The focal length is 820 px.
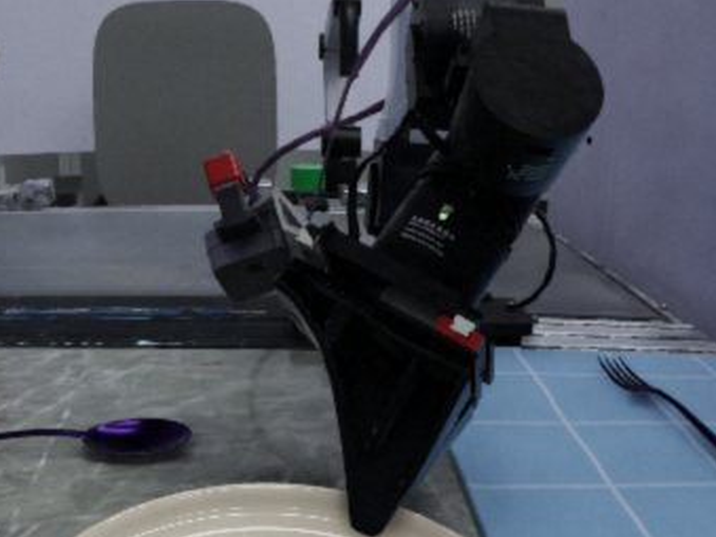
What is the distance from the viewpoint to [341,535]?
1.098 feet

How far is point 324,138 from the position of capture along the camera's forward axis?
4.155ft

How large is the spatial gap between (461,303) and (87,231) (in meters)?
0.739

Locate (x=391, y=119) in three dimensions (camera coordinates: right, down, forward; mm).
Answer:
(26, -109, 600)

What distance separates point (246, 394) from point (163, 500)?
21.3 centimetres

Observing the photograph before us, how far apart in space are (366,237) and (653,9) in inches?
16.93

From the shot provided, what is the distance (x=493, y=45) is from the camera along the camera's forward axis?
33.3cm

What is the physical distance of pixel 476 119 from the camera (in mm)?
337

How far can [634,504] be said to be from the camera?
1.393 ft

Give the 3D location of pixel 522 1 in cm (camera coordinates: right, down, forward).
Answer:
(9.0, -14.3, 42.4)

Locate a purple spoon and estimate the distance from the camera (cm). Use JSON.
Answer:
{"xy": [121, 434], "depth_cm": 46.1}

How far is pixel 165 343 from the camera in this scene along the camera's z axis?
2.032 ft

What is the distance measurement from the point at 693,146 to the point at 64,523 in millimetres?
658

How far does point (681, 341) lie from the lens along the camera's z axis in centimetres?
71.0

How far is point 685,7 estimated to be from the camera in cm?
75.9
